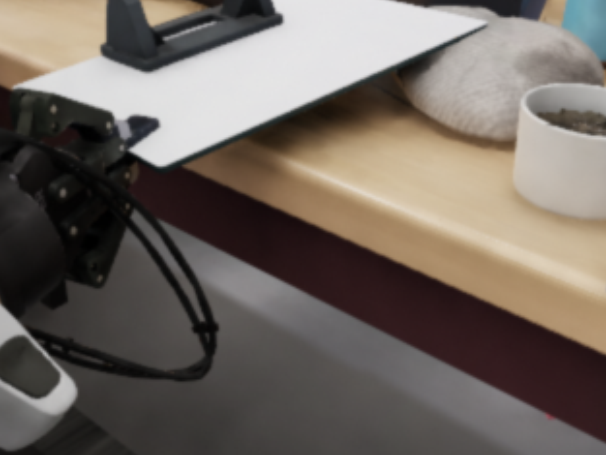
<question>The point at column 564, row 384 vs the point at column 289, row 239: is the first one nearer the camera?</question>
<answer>yes</answer>
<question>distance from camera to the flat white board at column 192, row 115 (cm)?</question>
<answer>54.8 cm</answer>
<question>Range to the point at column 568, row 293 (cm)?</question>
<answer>46.5 cm</answer>
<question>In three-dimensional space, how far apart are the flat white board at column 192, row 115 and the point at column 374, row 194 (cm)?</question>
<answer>12.8 cm</answer>
